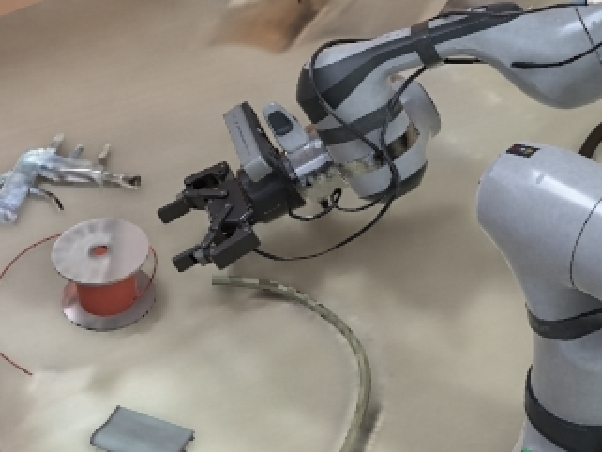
Give me the range from the camera to the olive-beige hose near (280,287).
[1] 3.6 m
[2] 1.8 m
[3] 0.9 m
Answer: [2]
what depth is the metal air gun near (79,167) at
[1] 1.0 m
[2] 3.9 m
[3] 2.0 m
Answer: [3]
How far does the spot at (477,47) lie from the point of view of this shot?
[1] 1.7 m
[2] 0.6 m
[3] 1.0 m
[4] 2.8 m
Answer: [1]
Give me the range from the camera to the spot at (14,175).
[1] 4.3 m
[2] 2.0 m
[3] 0.4 m
[4] 0.9 m
Answer: [2]
How far are the olive-beige hose near (280,287) and the metal air gun near (79,167) from each other?
[1] 0.5 m
[2] 0.4 m
Answer: [2]
Say the depth of the spot at (361,165).
[1] 1.7 m
[2] 3.7 m
Answer: [1]
Need depth of the spot at (559,203) from the camera.
[1] 11.3 m
[2] 2.8 m
[3] 1.4 m
[4] 5.6 m
Answer: [3]
